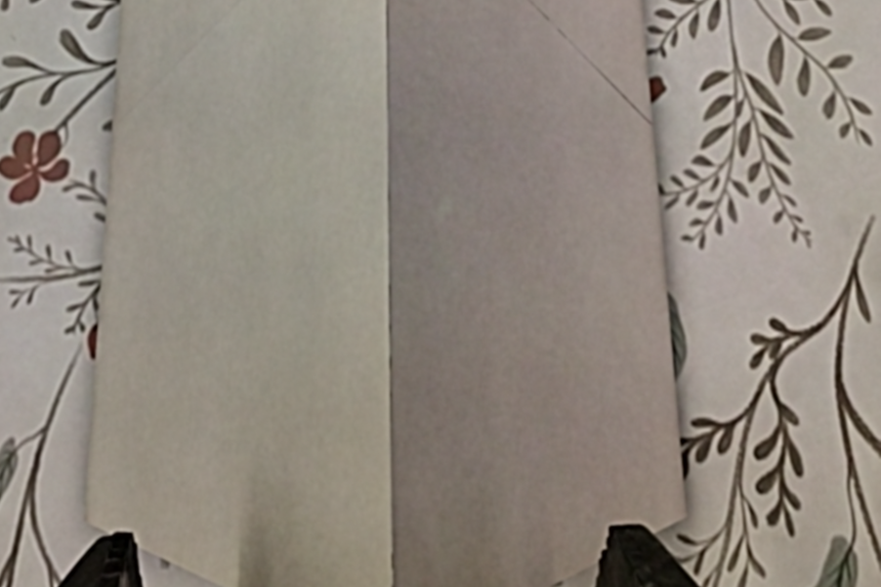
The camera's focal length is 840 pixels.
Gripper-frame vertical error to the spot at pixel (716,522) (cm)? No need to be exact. In the end effector's frame, the vertical correction needed to align with the spot at pixel (716,522) is 8cm down.
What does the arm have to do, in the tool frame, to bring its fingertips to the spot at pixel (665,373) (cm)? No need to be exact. It's 7cm to the right, 5cm down and 8cm forward in the gripper's frame.
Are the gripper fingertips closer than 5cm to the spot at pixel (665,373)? No
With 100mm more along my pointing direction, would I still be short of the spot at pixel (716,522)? No
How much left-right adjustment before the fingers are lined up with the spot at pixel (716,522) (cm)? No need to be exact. About 8cm to the right.
